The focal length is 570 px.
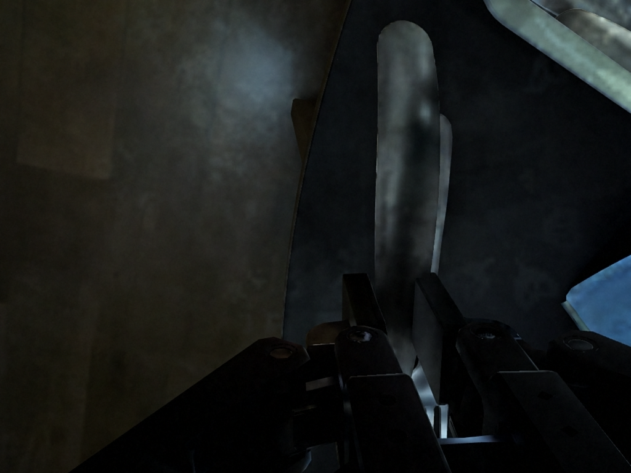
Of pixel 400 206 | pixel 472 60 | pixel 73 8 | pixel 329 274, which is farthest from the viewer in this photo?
pixel 73 8

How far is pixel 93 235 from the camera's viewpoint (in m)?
0.981

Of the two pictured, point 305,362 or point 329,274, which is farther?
point 329,274

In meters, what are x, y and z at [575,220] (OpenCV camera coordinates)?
(0.108, -0.007, 0.236)

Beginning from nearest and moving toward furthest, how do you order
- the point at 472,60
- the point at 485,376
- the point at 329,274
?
1. the point at 485,376
2. the point at 472,60
3. the point at 329,274

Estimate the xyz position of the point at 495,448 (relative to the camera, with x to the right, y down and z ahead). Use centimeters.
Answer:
(2.9, 3.5, 9.3)

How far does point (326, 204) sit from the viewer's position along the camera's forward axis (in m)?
0.226

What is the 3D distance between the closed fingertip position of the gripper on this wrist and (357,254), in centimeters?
6.7

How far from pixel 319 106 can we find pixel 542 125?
8.8 cm

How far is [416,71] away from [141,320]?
0.990 m

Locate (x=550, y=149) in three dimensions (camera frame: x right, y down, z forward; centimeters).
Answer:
(9.3, -3.5, 22.5)

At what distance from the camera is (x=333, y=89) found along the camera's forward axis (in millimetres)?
210

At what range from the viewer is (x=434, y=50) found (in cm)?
20.8

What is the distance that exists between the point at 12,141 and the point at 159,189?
241mm

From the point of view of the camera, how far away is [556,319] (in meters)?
0.253

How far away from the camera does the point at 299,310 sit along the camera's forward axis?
0.792 ft

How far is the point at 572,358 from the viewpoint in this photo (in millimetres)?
114

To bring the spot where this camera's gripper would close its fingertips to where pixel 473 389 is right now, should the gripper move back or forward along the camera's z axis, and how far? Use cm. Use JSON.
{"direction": "back", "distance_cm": 4.7}

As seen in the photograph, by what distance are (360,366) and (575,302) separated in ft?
0.561

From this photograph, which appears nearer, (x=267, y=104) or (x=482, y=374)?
(x=482, y=374)

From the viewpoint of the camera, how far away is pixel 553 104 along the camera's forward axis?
21.9 cm

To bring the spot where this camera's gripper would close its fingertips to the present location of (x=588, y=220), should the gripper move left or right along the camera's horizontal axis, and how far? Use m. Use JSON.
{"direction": "right", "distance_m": 0.093}

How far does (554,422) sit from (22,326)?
1110mm

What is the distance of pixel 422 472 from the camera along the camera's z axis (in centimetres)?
7.7

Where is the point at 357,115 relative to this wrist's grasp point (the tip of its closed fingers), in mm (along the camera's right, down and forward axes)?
(-6, -66, 45)

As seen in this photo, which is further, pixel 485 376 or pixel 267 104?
pixel 267 104

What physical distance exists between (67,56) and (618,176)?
86.0cm
